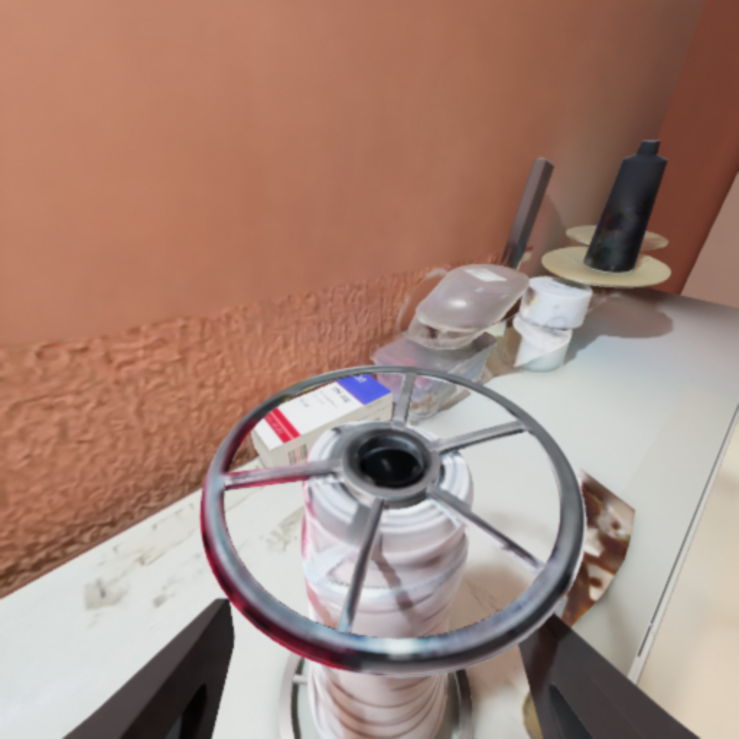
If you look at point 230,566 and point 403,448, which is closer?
point 230,566

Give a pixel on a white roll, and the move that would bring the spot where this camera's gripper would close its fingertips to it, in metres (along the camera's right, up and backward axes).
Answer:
(523, 344), offset (0.158, 0.085, -0.293)

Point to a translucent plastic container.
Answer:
[468, 296]

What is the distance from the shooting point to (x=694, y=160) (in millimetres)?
934

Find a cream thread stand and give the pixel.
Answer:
(575, 269)

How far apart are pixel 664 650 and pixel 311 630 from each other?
0.718ft

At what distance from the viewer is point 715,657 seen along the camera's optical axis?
0.179 meters

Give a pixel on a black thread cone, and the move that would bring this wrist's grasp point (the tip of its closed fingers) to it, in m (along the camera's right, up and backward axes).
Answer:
(632,211), offset (0.243, 0.206, -0.254)

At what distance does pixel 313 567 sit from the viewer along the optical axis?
93 mm

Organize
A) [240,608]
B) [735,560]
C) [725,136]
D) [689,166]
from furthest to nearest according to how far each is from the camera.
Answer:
[725,136]
[689,166]
[735,560]
[240,608]

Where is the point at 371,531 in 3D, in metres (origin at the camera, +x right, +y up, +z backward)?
(0.000, -0.034, -0.076)

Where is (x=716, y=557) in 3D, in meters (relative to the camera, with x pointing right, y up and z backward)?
(0.208, -0.113, -0.220)

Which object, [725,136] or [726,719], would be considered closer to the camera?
[726,719]

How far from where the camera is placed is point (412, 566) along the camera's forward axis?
0.081 m

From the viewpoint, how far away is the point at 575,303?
367 mm

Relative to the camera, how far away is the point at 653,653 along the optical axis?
18.0 cm

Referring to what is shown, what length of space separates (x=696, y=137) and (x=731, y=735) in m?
1.163

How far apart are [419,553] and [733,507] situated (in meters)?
0.297

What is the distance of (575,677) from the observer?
6.4 cm

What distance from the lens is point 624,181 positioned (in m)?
0.337

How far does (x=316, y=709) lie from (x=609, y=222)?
43.0 centimetres
